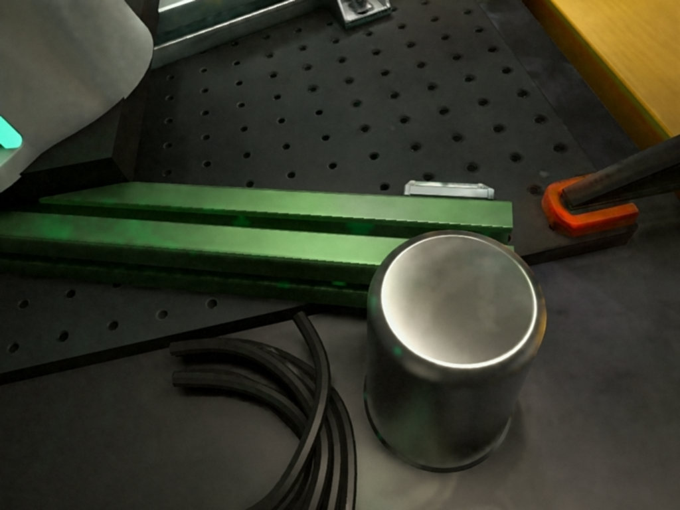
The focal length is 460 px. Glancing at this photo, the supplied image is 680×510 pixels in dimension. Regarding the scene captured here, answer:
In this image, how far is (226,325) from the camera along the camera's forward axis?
0.227m

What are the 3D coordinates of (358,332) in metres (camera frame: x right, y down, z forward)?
(0.009, 0.038, 0.227)

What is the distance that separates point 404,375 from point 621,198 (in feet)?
0.553

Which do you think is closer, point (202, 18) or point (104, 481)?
point (104, 481)

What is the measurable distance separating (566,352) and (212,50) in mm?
324

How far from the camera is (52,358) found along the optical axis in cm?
22.5

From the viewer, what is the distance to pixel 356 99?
1.007ft

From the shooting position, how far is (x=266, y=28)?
1.204 feet

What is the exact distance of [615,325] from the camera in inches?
8.45

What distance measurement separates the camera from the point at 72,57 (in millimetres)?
218

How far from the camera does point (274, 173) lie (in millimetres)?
277

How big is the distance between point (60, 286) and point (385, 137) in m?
0.203

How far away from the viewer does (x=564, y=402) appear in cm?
19.8

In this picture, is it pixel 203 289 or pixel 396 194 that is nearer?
pixel 203 289

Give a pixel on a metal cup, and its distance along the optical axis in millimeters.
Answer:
(435, 348), 122 millimeters

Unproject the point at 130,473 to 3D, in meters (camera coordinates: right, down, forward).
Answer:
(-0.092, 0.096, 0.203)

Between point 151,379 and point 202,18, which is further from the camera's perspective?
point 202,18

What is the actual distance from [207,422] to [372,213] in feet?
0.398
